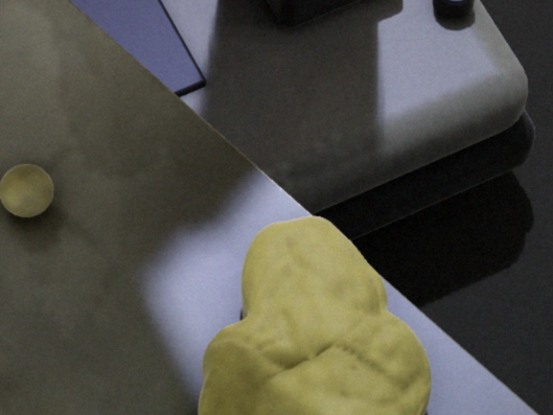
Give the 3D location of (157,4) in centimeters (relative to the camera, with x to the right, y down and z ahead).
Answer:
(-11.3, -19.3, 219.8)

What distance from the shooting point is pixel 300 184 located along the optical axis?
2131 mm

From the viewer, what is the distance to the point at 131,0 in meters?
2.20

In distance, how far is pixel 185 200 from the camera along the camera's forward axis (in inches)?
55.52

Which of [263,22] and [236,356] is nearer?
[236,356]

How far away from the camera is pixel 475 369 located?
1360mm

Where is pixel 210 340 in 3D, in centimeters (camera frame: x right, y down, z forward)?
(-3.9, 7.8, 136.6)

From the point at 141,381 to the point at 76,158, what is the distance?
0.15 m

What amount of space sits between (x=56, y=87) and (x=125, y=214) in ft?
0.33

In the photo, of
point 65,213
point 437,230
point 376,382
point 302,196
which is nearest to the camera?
point 376,382

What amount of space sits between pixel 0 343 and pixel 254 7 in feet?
2.94

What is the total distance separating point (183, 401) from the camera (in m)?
1.35

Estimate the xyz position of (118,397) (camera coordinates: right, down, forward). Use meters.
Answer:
(-0.092, 0.111, 1.348)

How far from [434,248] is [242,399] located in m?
1.03

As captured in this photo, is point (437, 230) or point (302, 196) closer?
point (302, 196)

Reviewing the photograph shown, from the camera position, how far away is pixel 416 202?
223.9 cm

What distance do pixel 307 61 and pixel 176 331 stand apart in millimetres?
843

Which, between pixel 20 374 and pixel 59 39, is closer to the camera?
pixel 20 374

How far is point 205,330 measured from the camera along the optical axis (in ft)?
4.49

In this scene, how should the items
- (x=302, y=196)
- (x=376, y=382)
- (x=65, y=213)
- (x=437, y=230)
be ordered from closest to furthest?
(x=376, y=382), (x=65, y=213), (x=302, y=196), (x=437, y=230)

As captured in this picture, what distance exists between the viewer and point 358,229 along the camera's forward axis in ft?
7.31

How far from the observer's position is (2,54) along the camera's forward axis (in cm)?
145.7

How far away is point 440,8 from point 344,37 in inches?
3.75
